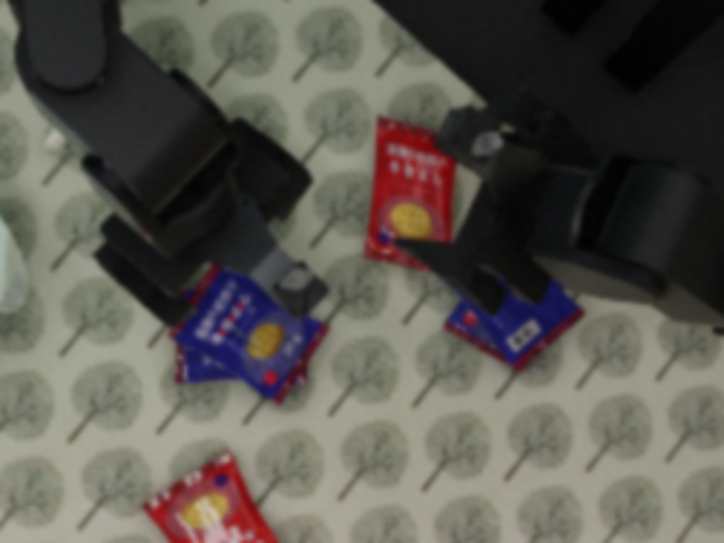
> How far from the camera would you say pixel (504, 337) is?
1083 millimeters
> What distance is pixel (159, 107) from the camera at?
792 millimeters
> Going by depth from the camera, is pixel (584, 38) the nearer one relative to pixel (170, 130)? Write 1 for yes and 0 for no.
0
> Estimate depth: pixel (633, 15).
1667 millimeters
